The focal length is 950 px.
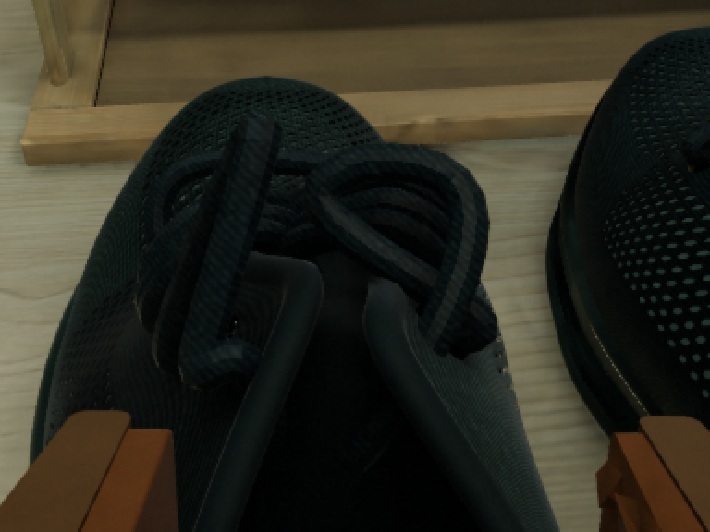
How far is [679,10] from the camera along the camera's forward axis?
383mm

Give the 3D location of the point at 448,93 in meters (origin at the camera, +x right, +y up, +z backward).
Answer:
(0.032, 0.059, -0.326)

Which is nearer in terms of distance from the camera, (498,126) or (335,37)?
(498,126)

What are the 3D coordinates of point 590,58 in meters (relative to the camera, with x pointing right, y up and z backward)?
(0.087, 0.077, -0.353)

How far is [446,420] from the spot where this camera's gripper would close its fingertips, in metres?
0.032

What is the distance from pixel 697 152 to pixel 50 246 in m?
0.181

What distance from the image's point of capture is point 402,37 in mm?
364

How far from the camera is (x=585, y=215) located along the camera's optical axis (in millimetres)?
239

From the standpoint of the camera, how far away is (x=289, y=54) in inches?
13.91

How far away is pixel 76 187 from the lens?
300 mm

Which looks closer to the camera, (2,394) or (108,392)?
(108,392)

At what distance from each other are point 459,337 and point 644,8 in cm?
30.7

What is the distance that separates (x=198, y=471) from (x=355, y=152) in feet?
0.143

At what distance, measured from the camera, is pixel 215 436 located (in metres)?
0.108

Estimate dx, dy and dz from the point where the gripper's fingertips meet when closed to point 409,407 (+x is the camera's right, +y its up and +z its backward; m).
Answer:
(0.004, 0.002, -0.031)

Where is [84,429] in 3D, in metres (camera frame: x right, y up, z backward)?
(-0.019, -0.011, -0.065)

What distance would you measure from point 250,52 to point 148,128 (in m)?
0.064

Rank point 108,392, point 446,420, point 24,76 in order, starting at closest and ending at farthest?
point 446,420 < point 108,392 < point 24,76

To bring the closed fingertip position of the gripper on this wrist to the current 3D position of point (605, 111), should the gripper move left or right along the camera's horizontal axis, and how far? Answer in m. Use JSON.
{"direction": "right", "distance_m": 0.066}

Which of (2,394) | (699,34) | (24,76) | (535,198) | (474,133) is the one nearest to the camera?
(2,394)

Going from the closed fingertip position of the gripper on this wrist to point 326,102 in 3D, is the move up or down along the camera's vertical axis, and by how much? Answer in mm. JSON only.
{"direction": "up", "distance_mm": 58}

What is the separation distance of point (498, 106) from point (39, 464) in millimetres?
276

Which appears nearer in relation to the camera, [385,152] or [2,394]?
[385,152]

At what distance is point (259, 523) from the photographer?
117 mm

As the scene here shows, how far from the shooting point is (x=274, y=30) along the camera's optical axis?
367 millimetres

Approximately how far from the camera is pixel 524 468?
11.6 cm

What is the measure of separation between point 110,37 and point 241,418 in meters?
0.291
